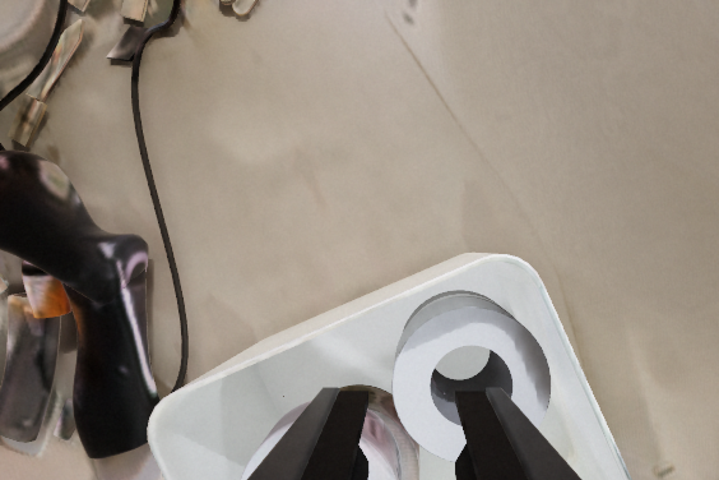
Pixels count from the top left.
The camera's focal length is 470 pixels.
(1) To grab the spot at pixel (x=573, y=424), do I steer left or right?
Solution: Right
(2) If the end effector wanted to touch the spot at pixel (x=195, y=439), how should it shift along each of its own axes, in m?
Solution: Left by 0.073 metres; down by 0.019 metres; forward by 0.040 metres
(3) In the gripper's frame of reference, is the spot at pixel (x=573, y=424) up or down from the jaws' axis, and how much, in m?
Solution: Down by 0.025 metres
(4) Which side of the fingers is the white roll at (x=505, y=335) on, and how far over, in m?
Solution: Right by 0.032 metres
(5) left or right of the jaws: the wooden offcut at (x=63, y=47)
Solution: Left
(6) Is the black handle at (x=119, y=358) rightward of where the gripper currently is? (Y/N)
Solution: N
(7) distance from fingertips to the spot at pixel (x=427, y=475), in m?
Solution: ~0.113 metres
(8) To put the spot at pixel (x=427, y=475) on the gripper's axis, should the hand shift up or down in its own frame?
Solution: Down
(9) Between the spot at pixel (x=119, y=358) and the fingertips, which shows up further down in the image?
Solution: The fingertips
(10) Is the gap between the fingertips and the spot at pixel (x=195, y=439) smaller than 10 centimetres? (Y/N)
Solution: Y
